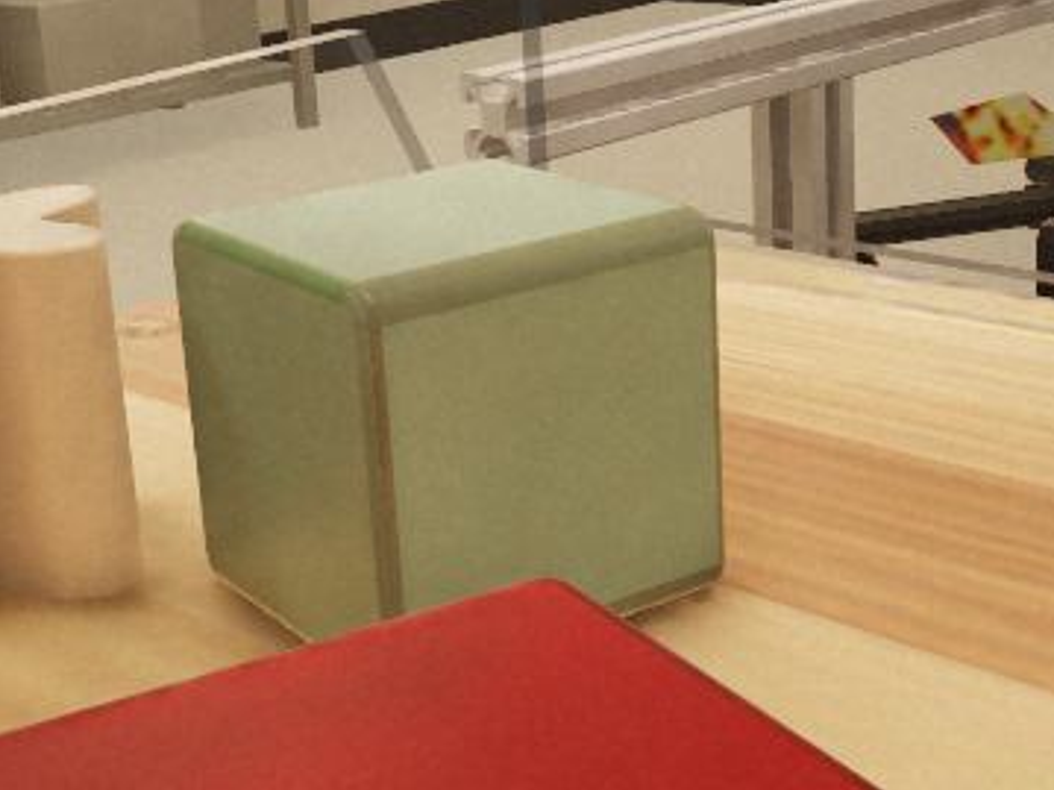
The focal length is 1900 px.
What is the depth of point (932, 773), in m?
0.114
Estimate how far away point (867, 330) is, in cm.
19.9
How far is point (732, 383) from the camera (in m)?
0.185
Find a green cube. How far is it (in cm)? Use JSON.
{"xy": [441, 444], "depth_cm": 12.3}
